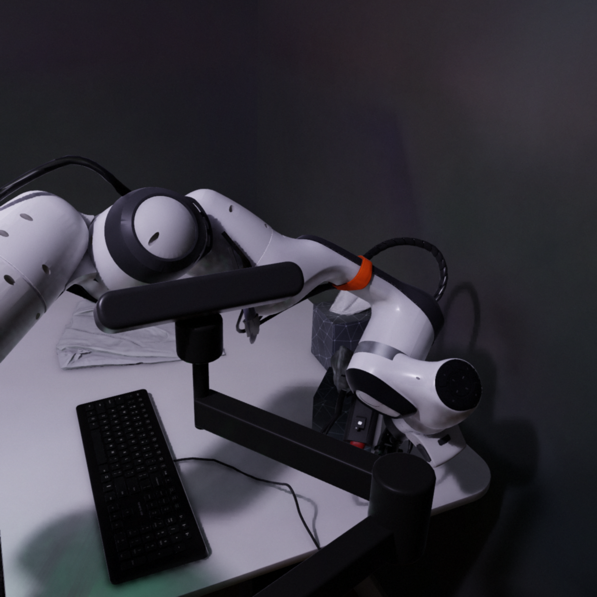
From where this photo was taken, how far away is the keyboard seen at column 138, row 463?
Approximately 112.2 centimeters
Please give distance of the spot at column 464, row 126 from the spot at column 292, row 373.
Approximately 62.2 centimeters
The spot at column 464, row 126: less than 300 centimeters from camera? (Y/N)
Y
